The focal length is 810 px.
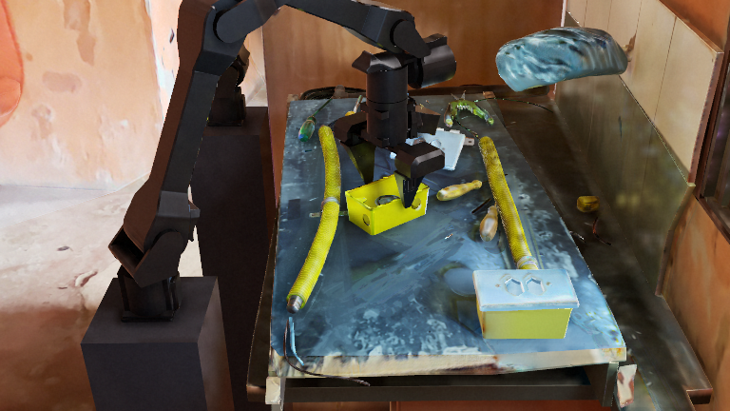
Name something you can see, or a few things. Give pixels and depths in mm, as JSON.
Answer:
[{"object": "double outlet box", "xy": [519, 304], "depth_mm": 921}, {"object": "green snips", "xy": [461, 102], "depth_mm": 1564}, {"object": "yellow screwdriver", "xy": [475, 185], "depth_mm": 1272}, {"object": "green screwdriver", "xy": [310, 122], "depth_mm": 1474}, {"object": "yellow conduit", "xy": [294, 304], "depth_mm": 985}]

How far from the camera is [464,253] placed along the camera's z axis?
112.0cm

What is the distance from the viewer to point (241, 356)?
1.741 meters

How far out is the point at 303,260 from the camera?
3.651 feet

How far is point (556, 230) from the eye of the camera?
1.168 metres

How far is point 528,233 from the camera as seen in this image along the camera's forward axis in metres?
1.163

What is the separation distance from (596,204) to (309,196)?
489mm

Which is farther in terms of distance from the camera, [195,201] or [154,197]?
[195,201]

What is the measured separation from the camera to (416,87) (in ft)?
3.727

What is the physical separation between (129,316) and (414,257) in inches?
15.03

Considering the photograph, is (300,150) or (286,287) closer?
(286,287)

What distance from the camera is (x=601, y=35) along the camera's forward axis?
123.5cm

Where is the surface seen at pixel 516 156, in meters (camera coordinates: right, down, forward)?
(0.259, -0.084, 1.384)

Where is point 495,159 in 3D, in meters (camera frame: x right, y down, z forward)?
(0.210, -0.074, 1.305)

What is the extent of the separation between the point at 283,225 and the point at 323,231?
0.301 ft

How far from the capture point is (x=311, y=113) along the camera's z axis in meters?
1.567

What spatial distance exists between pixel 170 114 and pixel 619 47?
27.88 inches
